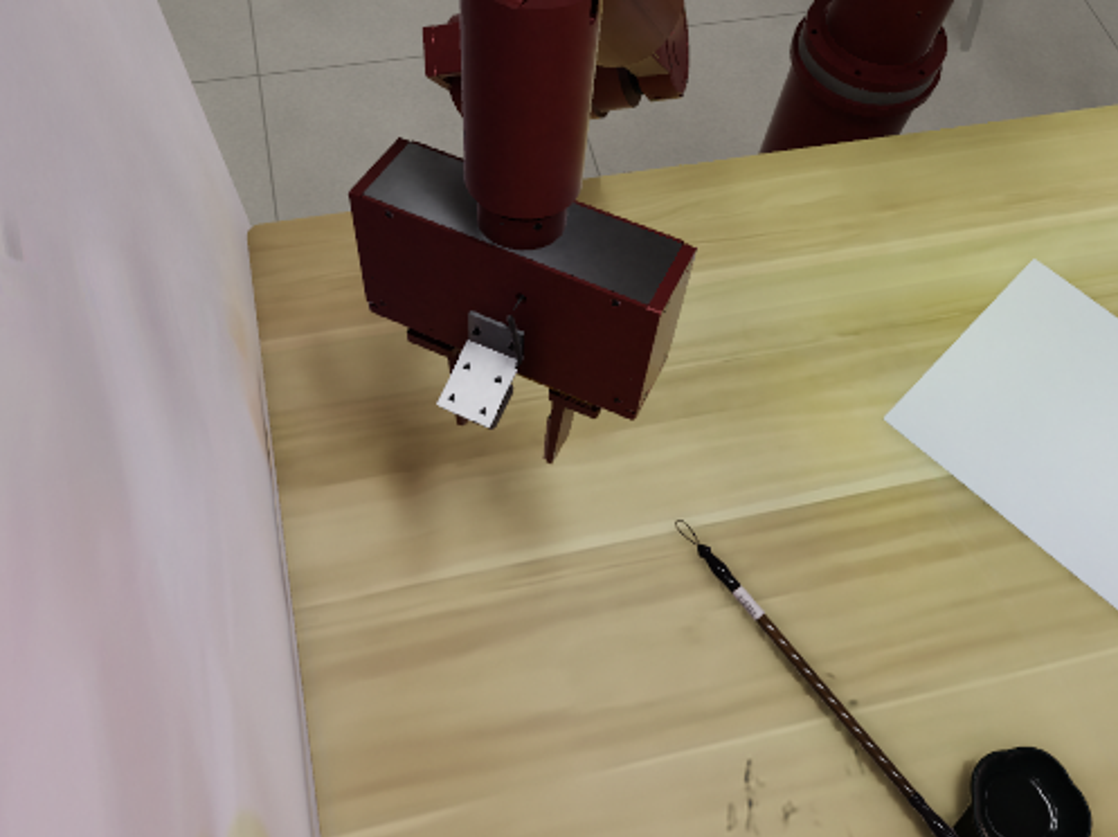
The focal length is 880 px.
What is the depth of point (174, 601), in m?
0.37
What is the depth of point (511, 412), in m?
0.62
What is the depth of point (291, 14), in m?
1.80
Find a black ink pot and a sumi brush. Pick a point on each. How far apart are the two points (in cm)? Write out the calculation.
Black ink pot: at (1008, 811), depth ≈ 52.3 cm
Sumi brush: at (887, 768), depth ≈ 52.0 cm
Gap in the image plane ≈ 7.8 cm
Depth gap = 52.3 − 52.0 = 0.3 cm
Distance = √(gap in the image plane² + depth gap²) = √(7.8² + 0.3²) = 7.8 cm
